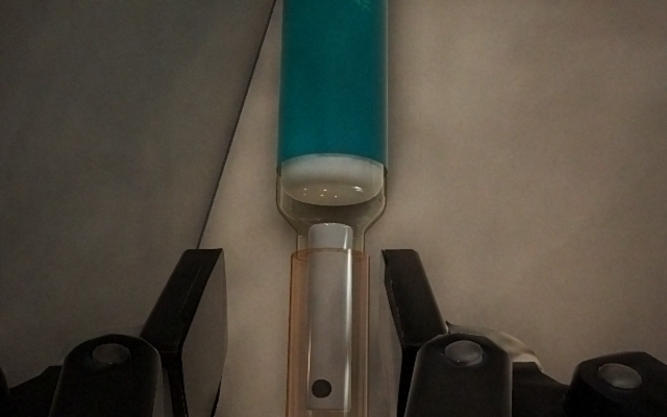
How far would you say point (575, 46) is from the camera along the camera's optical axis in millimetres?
162

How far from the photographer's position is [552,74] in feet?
0.531

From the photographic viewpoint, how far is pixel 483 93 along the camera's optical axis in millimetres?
165

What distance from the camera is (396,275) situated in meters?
0.125

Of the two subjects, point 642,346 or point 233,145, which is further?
point 233,145

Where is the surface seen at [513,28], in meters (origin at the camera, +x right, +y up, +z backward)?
(0.040, 0.040, -0.167)

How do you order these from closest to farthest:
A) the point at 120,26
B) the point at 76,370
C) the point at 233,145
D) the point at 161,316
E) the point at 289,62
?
the point at 76,370, the point at 161,316, the point at 120,26, the point at 289,62, the point at 233,145

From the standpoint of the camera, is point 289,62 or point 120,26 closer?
point 120,26

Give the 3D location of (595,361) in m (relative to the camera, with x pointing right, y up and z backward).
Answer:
(0.033, -0.019, -0.094)

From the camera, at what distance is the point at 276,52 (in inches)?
7.20

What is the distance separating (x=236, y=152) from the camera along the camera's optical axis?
0.587ft

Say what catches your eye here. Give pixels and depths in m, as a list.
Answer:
- small bottle (318, 111): 0.150 m

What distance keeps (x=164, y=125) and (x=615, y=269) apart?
0.095m

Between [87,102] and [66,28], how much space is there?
14mm

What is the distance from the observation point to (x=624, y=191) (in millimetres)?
151

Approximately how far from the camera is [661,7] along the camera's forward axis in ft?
0.521

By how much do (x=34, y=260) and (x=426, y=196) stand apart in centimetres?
8.0

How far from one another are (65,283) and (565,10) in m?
0.118
